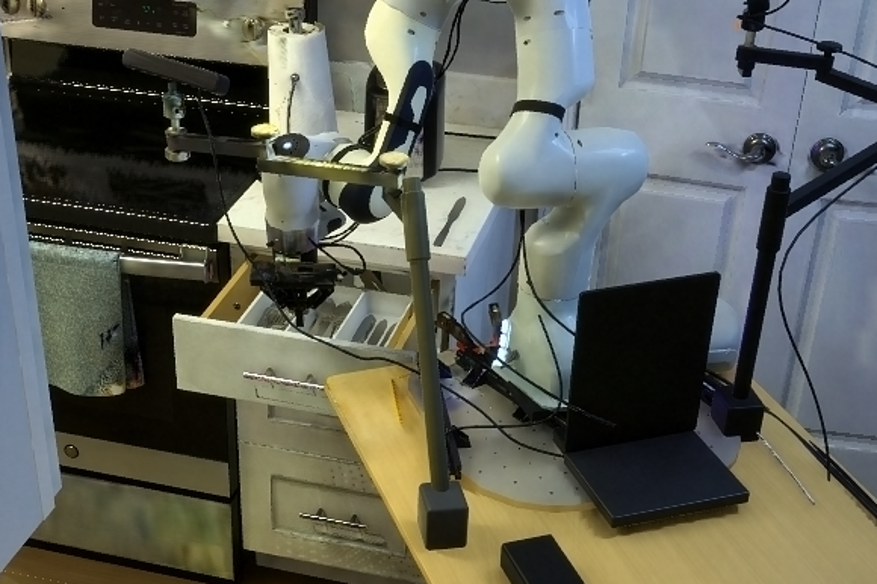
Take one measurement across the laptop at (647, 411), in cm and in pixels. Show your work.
Physical size ≈ 33.1 cm
Edges: (631, 284), (662, 518)
Apparent size = √((662 - 631)² + (518 - 284)²) = 236 px
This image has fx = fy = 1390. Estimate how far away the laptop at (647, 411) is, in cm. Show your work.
Depth = focal length · physical size / apparent size = 1390 · 33.1 / 236 = 195.0 cm
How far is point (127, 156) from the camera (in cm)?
292.9
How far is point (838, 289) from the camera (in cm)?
302.3
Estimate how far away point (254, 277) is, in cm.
219.5
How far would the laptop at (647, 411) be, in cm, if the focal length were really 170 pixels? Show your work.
Depth = focal length · physical size / apparent size = 170 · 33.1 / 236 = 23.8 cm
